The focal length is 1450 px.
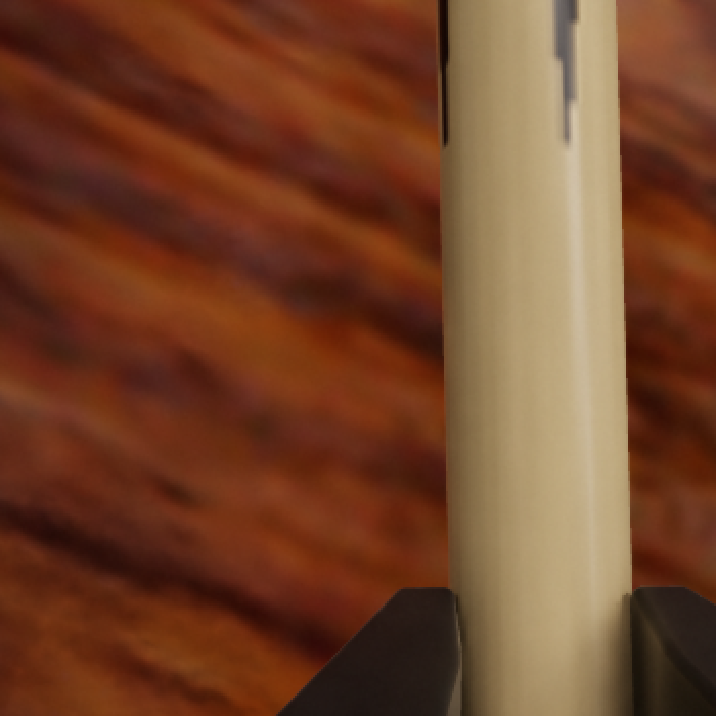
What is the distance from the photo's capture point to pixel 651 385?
0.207m

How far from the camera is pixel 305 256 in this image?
0.665 feet

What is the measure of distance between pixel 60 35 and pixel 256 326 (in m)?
0.049

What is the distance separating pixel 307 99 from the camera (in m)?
0.208

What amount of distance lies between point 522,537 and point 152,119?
0.117 m

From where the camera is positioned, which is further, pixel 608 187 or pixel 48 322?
pixel 48 322

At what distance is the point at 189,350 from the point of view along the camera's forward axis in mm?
197

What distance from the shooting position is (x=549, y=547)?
0.102 metres

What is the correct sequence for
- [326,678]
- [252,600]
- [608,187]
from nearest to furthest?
[326,678]
[608,187]
[252,600]

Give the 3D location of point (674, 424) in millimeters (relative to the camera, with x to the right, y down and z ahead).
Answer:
(46, 10, 206)

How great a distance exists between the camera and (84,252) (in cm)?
19.7

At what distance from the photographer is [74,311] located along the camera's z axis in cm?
19.5

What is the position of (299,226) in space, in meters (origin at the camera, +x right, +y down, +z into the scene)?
(-0.008, -0.019, 0.203)

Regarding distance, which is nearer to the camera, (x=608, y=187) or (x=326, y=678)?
(x=326, y=678)

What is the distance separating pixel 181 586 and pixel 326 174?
0.199 ft

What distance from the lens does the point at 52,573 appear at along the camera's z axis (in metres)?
0.188

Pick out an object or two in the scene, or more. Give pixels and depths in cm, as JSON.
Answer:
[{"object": "wooden cue stick", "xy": [551, 109], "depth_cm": 10.9}]

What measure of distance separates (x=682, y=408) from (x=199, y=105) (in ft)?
0.267
